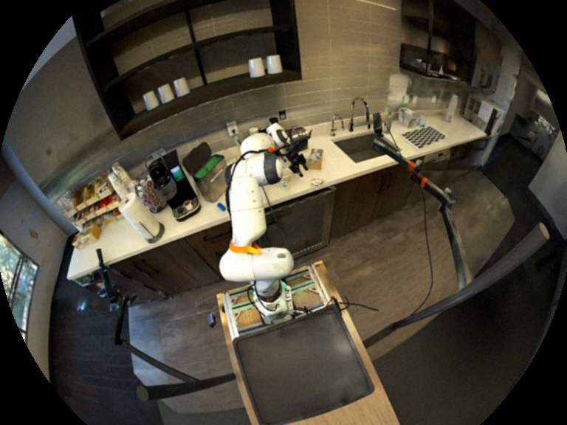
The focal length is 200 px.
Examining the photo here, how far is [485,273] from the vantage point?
286 mm

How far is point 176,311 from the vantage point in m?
1.607

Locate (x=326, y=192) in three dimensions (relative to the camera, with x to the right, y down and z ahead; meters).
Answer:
(0.282, -0.133, 1.278)

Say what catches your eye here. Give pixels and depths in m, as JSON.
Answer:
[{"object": "dark grey tray", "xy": [290, 372], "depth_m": 0.577}, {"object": "cabinet door", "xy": [150, 280], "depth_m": 1.363}, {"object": "checkerboard mat", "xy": [431, 135], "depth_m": 1.587}, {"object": "black coffeemaker", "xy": [167, 182], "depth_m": 1.018}, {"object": "lidded container", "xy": [203, 165], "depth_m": 1.198}]

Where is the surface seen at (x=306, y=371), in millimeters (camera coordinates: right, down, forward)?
(86, 589, 572)

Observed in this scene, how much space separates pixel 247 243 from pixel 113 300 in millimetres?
577

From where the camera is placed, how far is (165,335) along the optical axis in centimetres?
144.3

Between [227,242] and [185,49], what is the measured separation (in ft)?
4.067

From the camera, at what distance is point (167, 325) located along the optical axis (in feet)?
4.952

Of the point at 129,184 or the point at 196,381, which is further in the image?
the point at 129,184

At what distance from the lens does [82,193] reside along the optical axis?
3.616ft

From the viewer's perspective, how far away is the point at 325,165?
1377 mm

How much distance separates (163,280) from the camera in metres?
1.433

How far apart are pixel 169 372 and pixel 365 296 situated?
1574 mm

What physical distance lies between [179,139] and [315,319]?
143.6 centimetres

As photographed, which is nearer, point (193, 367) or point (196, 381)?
point (196, 381)

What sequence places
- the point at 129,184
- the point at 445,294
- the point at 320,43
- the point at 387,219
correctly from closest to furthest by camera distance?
1. the point at 320,43
2. the point at 129,184
3. the point at 445,294
4. the point at 387,219

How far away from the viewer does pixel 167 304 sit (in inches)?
65.27
